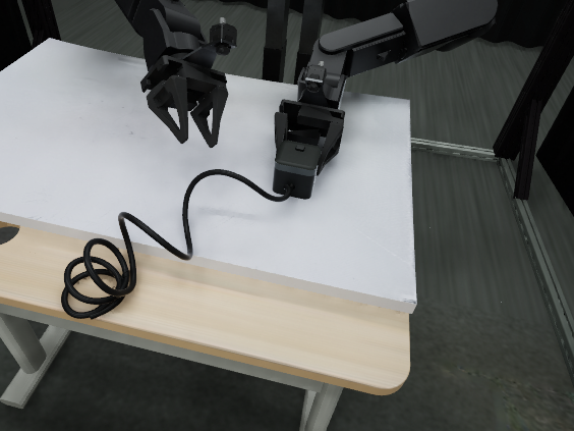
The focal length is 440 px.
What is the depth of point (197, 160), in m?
0.69
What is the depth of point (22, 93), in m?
0.80
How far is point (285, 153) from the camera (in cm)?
62.5
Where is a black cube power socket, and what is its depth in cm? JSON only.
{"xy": [298, 157], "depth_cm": 62.0}
